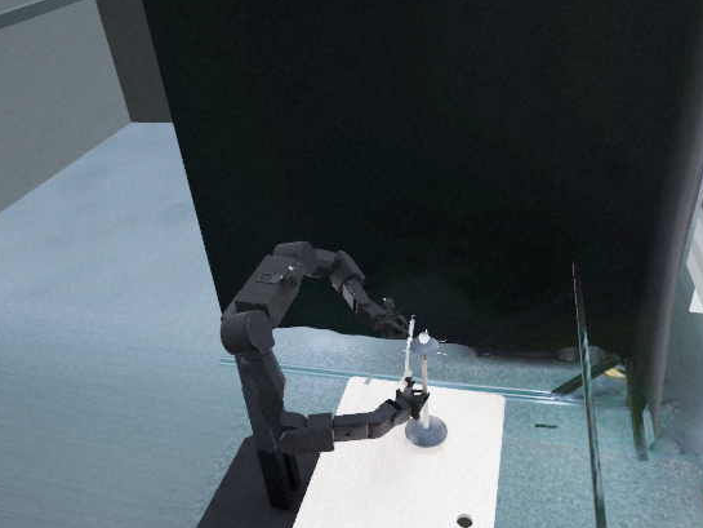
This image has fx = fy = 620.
Input: distance from camera to the pole stand located at 434,434 (meters)?
Output: 2.1
Input: distance from camera to the spot at 297,506 (meters)?
Output: 2.5
Input: distance from camera to the spot at 279,488 (meters)?
Output: 2.5
